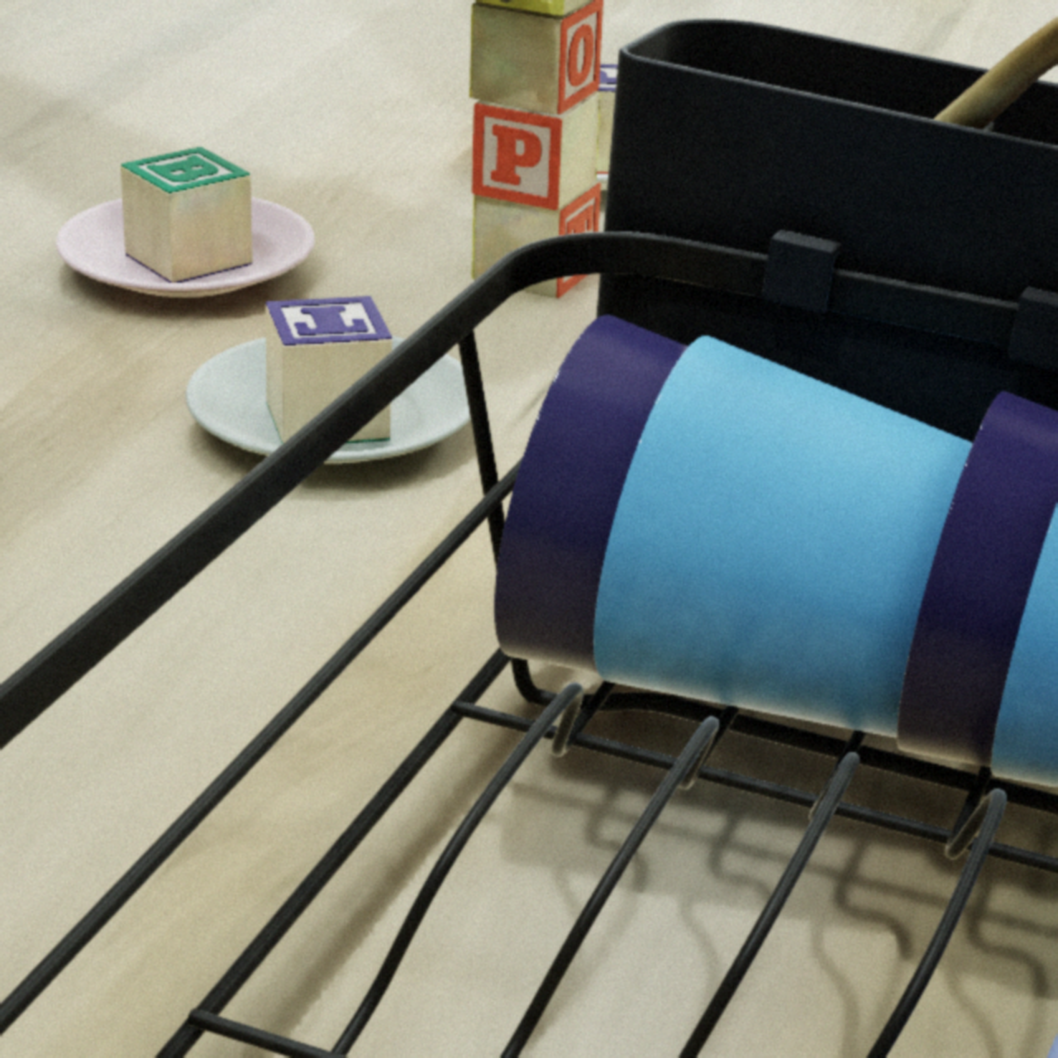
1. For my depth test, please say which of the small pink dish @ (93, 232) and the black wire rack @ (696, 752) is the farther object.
small pink dish
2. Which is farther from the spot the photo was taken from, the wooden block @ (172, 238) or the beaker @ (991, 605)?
wooden block
